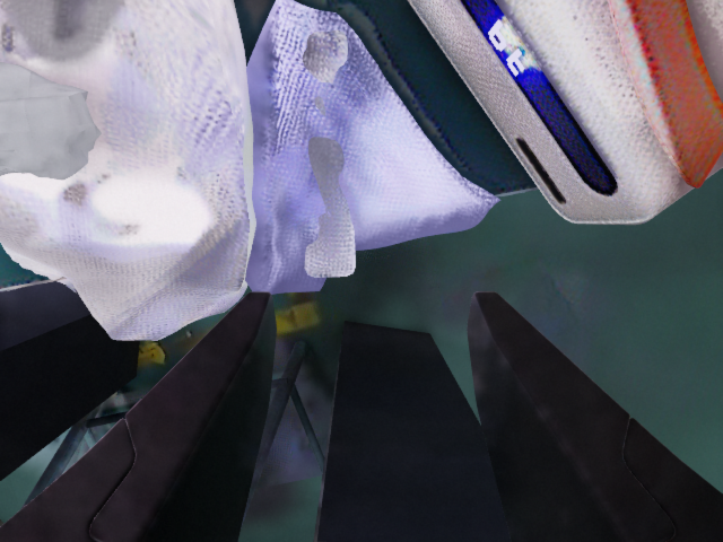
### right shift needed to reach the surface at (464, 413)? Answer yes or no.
Yes

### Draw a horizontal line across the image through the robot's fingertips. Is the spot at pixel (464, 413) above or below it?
In the image, the spot at pixel (464, 413) is below the robot's fingertips.

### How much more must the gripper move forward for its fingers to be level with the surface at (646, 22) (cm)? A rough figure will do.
About 9 cm along the axis.

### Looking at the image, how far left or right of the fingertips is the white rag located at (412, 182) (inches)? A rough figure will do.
I'd say 1 in to the right.

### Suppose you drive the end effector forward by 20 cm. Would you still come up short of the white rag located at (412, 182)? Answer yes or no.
No

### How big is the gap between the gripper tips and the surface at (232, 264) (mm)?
Close to 148 mm.

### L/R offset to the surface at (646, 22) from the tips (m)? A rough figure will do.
0.08 m to the right, approximately.

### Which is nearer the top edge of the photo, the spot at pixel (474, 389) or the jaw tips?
The jaw tips are nearer the top of the photo than the spot at pixel (474, 389).

